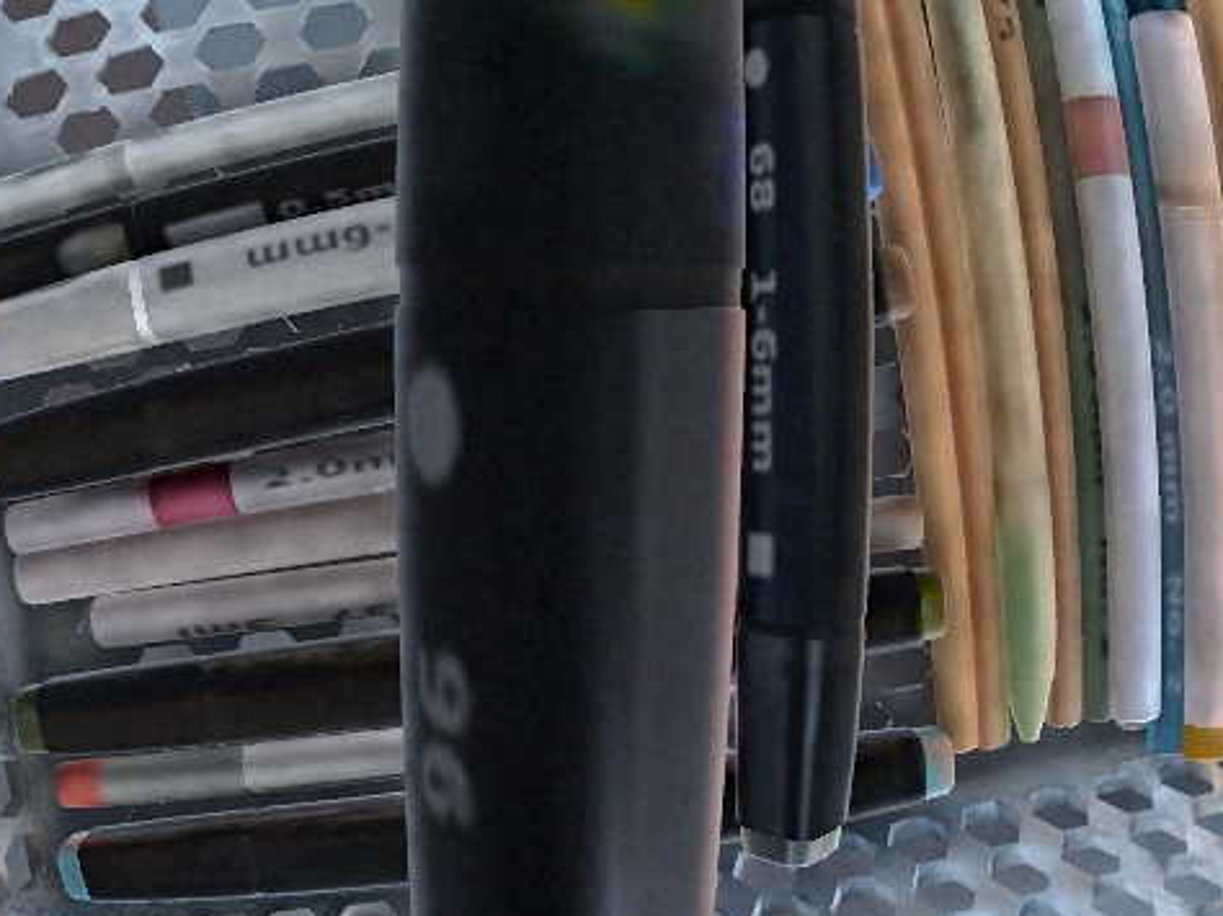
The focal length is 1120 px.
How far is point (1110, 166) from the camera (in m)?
0.157
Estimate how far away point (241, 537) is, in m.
0.170
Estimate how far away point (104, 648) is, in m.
0.182
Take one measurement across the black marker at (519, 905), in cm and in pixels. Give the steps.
Actual size: about 1.7 cm
Opposite edges: (410, 905), (714, 905)
Apparent size = 714 - 410 = 304 px
